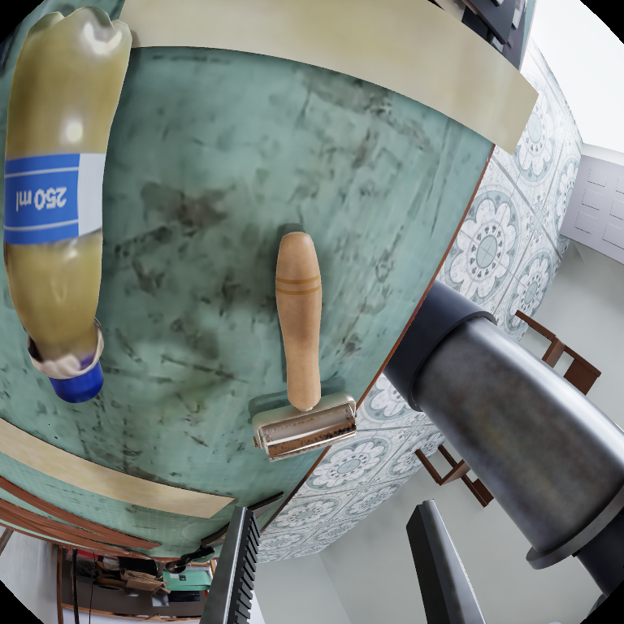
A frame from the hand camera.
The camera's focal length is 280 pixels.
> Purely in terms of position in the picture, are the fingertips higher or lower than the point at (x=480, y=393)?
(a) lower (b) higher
a
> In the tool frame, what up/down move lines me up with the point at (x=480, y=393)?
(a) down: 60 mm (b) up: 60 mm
a
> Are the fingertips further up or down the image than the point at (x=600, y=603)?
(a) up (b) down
a
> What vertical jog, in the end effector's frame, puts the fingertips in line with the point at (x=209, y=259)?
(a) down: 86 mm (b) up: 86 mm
b
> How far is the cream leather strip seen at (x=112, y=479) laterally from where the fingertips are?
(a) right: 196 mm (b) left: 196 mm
b
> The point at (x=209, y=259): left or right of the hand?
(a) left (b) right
a
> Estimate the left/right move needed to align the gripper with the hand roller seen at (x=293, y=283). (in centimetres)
Left: 1.8 cm
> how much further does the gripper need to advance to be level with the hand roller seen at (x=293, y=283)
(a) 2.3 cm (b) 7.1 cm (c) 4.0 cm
b
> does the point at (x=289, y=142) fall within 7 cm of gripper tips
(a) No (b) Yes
a
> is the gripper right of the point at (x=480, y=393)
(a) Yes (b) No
b
